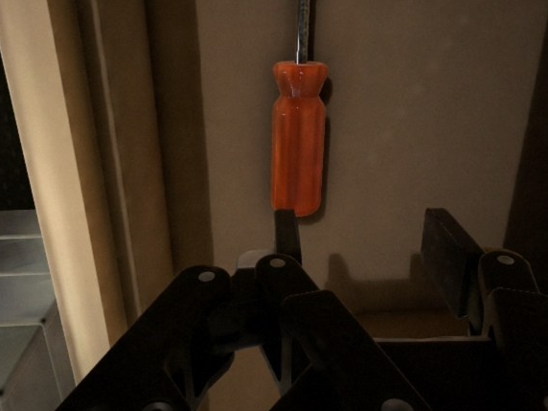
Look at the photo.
Input: what is distance of the surface at (423, 351) to the camera
Use inches.
Output: 3.7
Input: depth from camera for the screwdriver located at (290, 156)
Use inches.
Output: 10.4
Input: Depth estimate for the surface at (5, 259), please. Use inches.
Output: 17.7
Input: Let me know the depth of the surface at (145, 128). Use inches.
Output: 9.7
Input: The surface at (199, 301) — depth? Use inches.
Output: 4.3
Input: Estimate the camera's range to the surface at (196, 153). Use inches.
Output: 11.4
